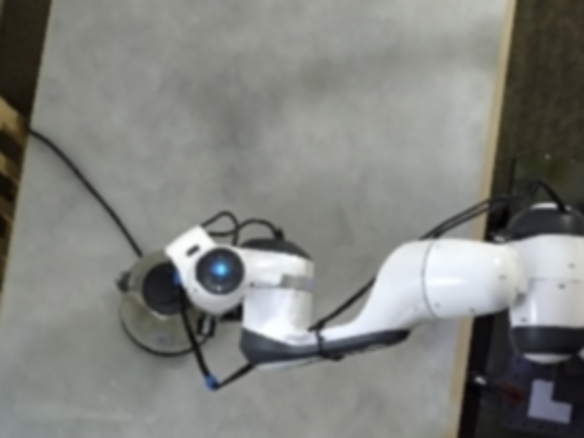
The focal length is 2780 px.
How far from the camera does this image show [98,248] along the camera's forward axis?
4.481 metres

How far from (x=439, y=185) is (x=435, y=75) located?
183 mm

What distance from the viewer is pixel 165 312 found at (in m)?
4.212

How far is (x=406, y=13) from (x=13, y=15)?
1019 millimetres

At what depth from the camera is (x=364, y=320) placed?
12.694ft

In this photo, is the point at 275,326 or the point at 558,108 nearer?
the point at 275,326

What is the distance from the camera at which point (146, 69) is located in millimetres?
4528

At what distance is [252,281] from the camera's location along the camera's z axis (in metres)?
3.918

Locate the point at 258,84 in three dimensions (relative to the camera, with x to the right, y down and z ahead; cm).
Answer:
(-5.4, -22.0, 453.8)

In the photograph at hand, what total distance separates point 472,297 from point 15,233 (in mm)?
976

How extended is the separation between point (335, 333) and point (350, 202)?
65.4 cm

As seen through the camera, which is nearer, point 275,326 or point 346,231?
point 275,326

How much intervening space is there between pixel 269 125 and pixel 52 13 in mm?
398

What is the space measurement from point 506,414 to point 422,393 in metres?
0.138

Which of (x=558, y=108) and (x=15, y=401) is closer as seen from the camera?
(x=15, y=401)

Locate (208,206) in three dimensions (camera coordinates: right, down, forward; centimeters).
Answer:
(-13.5, -2.0, 450.3)

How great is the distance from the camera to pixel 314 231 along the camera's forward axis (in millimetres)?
4509

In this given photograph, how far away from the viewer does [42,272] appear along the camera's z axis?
4468 mm

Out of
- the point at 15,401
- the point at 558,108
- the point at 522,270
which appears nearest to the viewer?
the point at 522,270

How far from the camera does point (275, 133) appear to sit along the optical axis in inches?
178.26

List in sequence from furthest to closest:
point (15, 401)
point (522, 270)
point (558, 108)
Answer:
point (558, 108), point (15, 401), point (522, 270)

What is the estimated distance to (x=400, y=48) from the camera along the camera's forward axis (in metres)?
4.563

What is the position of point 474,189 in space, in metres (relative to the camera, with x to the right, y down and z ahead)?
(0.298, -0.047, 4.538)
